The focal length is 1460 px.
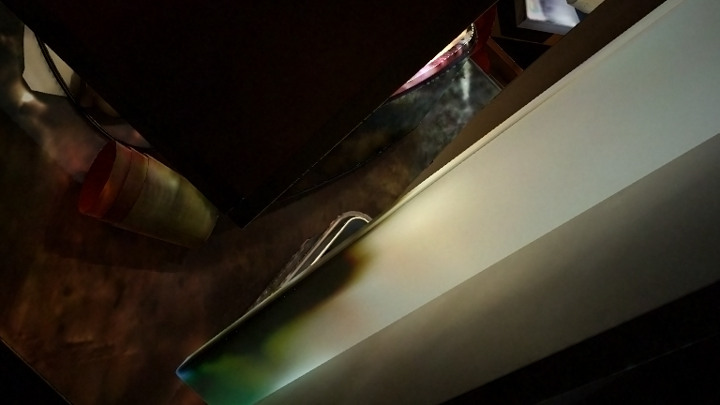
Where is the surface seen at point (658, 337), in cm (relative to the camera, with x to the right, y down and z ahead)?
(10.2, 4.6, 50.0)

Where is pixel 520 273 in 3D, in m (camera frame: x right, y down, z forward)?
(0.077, 0.034, 0.701)

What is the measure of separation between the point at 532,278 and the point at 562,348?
0.422 feet

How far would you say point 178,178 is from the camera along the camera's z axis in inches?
55.75

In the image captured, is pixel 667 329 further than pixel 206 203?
No

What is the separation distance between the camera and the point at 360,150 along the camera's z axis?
1.495m

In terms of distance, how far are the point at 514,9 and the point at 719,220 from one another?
1472 millimetres

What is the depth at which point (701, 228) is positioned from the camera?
52.0 centimetres

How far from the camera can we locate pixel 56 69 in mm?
1462

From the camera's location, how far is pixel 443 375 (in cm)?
66.3

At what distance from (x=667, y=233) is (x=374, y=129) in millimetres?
916

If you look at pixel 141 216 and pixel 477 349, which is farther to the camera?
pixel 141 216

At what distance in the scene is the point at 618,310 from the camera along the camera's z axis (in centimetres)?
52.3

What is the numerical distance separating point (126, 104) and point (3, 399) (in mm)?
752

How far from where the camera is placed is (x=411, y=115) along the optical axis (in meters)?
1.503

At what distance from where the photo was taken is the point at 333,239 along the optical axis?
1379mm
